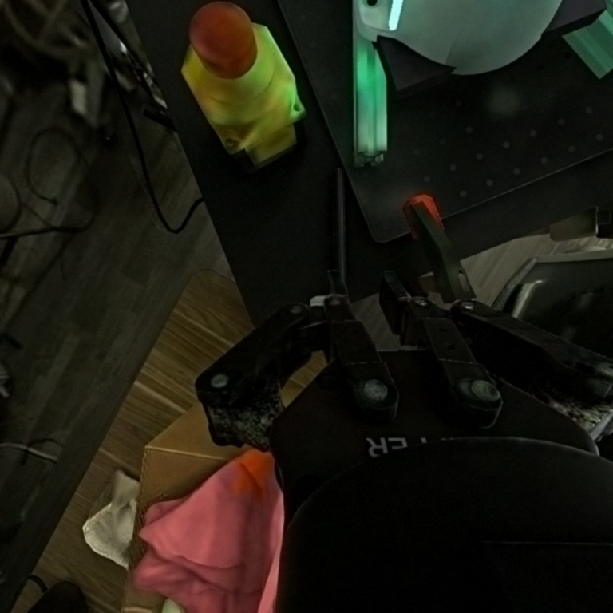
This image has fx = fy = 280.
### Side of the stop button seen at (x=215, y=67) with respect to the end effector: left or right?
left

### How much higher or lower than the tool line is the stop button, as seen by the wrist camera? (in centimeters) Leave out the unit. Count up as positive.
+12.3

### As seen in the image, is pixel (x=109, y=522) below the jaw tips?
yes

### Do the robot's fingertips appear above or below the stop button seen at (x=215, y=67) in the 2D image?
below

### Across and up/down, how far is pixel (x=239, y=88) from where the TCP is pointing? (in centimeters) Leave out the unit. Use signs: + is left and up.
(+8.6, +11.4)

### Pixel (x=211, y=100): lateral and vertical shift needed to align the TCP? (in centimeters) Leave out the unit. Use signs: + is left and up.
(+10.7, +10.8)

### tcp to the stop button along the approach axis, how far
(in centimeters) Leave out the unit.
8.1

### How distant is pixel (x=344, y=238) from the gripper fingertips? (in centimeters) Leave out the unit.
11.2

